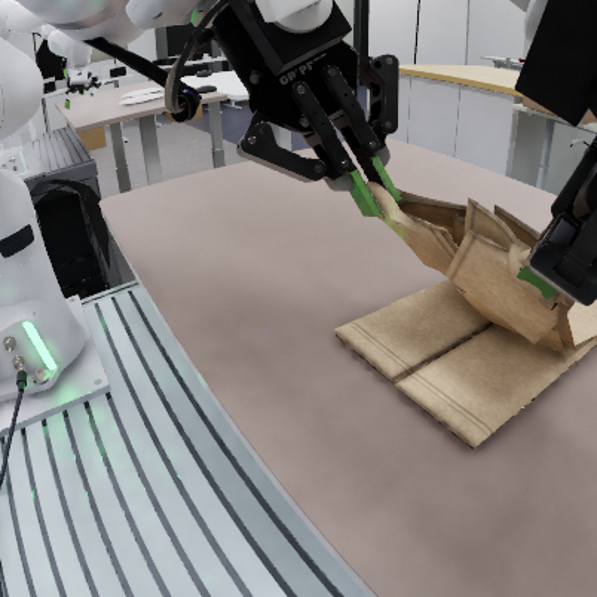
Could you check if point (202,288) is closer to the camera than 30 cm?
No
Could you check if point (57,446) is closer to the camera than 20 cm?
No
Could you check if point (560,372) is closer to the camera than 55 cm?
Yes
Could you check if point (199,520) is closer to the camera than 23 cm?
No
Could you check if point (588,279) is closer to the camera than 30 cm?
Yes
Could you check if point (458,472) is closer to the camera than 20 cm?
No
